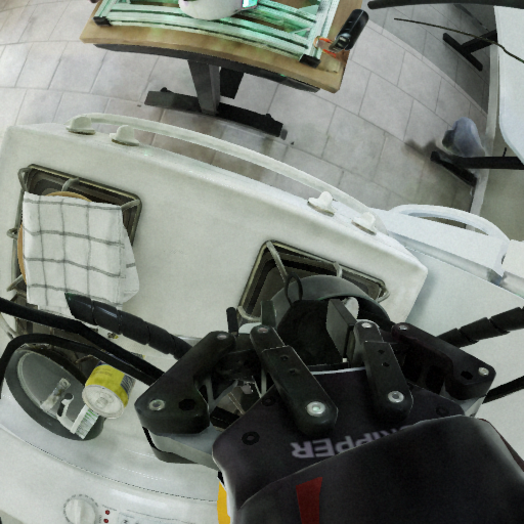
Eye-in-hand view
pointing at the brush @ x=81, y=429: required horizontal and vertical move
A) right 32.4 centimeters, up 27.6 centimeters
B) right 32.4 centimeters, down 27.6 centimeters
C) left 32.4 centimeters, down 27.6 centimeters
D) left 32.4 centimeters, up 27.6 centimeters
C) left 32.4 centimeters, down 27.6 centimeters
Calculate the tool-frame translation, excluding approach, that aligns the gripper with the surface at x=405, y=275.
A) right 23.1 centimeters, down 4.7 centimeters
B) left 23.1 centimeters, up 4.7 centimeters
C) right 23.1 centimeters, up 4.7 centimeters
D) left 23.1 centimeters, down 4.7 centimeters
A) right 23.1 centimeters, down 4.7 centimeters
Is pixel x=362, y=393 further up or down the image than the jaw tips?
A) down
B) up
A) down
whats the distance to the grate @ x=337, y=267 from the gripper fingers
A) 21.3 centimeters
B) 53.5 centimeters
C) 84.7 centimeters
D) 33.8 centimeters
A) 21.3 centimeters
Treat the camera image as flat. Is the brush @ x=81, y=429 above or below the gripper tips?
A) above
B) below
B) below
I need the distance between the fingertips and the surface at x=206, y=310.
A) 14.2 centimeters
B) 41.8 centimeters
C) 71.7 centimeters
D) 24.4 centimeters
D) 24.4 centimeters
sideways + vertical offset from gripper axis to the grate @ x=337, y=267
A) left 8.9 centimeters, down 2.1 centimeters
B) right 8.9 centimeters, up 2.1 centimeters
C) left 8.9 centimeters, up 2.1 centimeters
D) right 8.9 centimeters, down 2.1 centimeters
D) right 8.9 centimeters, down 2.1 centimeters
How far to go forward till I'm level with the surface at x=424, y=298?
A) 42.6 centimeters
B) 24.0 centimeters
B) 24.0 centimeters
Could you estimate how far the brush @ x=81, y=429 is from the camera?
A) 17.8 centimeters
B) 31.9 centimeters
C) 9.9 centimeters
B) 31.9 centimeters
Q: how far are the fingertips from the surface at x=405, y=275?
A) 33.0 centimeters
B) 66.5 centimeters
A) 33.0 centimeters
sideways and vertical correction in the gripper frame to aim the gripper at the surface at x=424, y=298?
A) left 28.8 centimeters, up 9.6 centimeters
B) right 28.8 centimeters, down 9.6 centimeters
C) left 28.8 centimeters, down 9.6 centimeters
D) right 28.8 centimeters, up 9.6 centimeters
B) right 28.8 centimeters, down 9.6 centimeters
